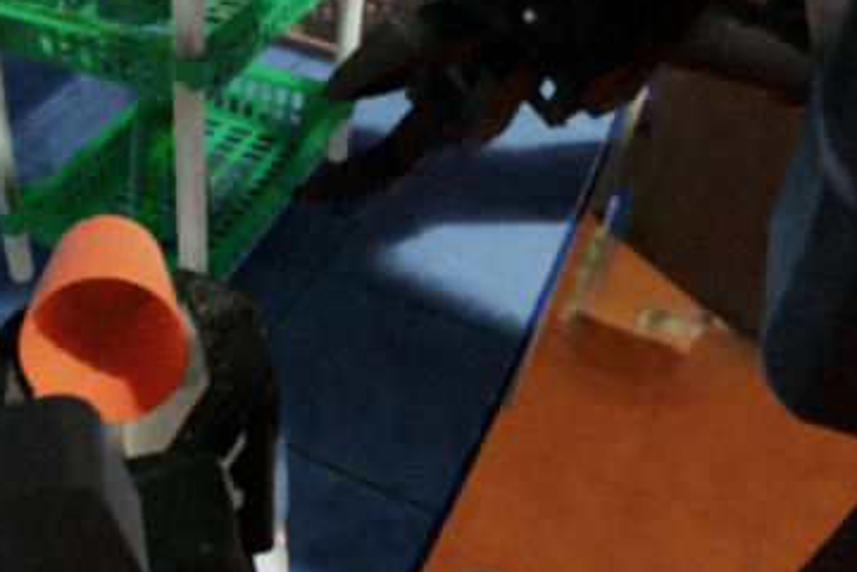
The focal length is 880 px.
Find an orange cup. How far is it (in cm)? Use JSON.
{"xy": [96, 311], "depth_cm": 42.5}
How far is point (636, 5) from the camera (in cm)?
56.6
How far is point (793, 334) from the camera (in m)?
0.38
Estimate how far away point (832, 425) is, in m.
0.39
